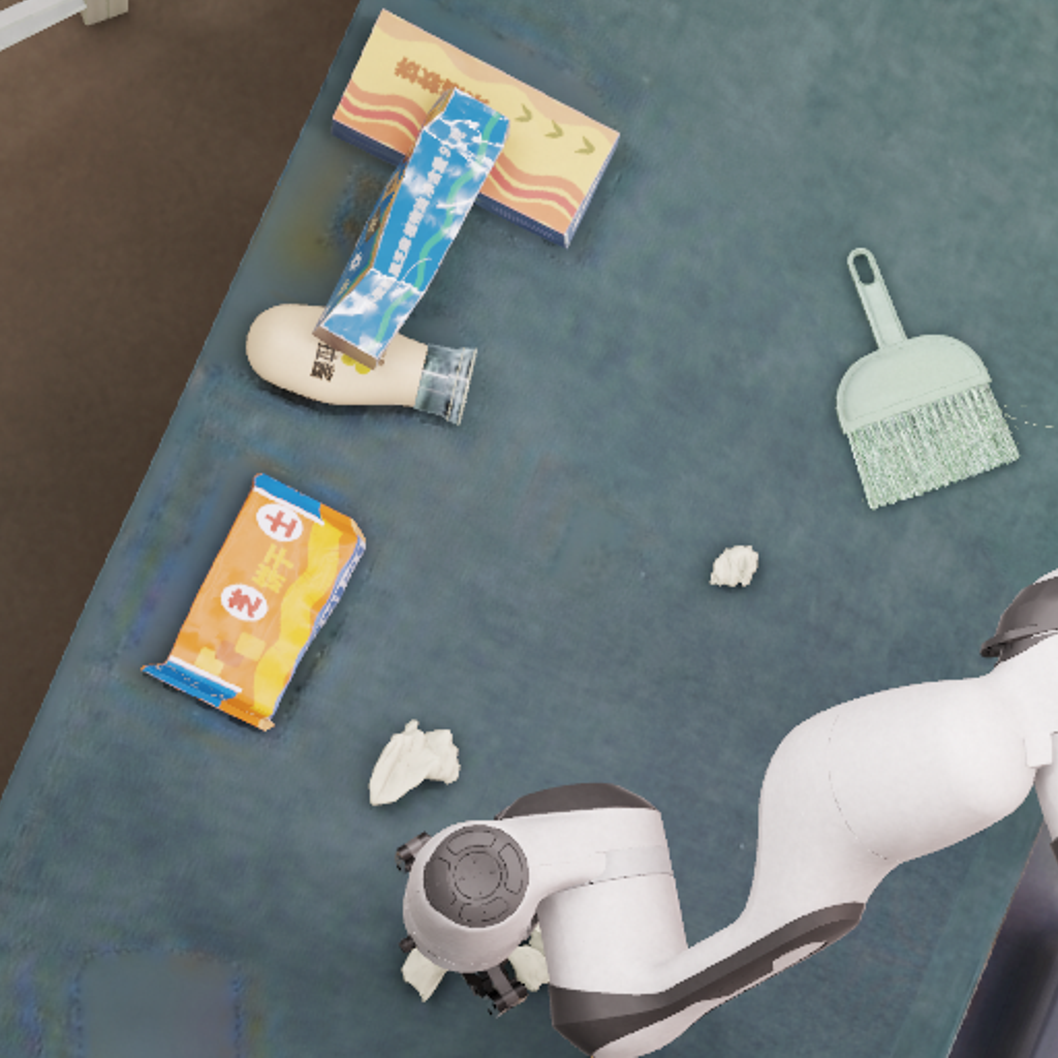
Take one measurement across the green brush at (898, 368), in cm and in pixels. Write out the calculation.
Physical span ≈ 10.4 cm
Edges: (836, 392), (964, 343)
Span in the image = √((964 - 836)² + (392 - 343)²) = 137 px
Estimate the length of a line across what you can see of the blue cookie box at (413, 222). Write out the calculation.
Physical span ≈ 21.1 cm
Edges: (343, 353), (480, 101)
Span in the image = √((480 - 343)² + (353 - 101)²) = 287 px
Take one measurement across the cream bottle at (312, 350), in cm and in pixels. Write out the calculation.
Physical span ≈ 13.0 cm
Edges: (250, 330), (417, 386)
Span in the image = √((417 - 250)² + (386 - 330)²) = 176 px
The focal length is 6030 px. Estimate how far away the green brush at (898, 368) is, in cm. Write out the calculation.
Distance = focal length × physical span / span in the image = 6030 × 10.4 / 137 = 457.8 cm
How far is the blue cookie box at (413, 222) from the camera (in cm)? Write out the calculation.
Distance = focal length × physical span / span in the image = 6030 × 21.1 / 287 = 443.3 cm
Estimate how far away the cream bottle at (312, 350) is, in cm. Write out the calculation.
Distance = focal length × physical span / span in the image = 6030 × 13.0 / 176 = 445.4 cm
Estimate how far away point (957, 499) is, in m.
4.494
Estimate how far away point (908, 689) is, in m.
3.900
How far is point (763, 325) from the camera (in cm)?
451.1
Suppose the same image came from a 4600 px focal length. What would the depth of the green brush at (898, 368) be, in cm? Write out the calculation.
Distance = focal length × physical span / span in the image = 4600 × 10.4 / 137 = 349.2 cm
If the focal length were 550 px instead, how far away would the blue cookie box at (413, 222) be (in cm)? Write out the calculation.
Distance = focal length × physical span / span in the image = 550 × 21.1 / 287 = 40.4 cm
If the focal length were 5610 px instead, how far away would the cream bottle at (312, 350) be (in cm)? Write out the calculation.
Distance = focal length × physical span / span in the image = 5610 × 13.0 / 176 = 414.4 cm
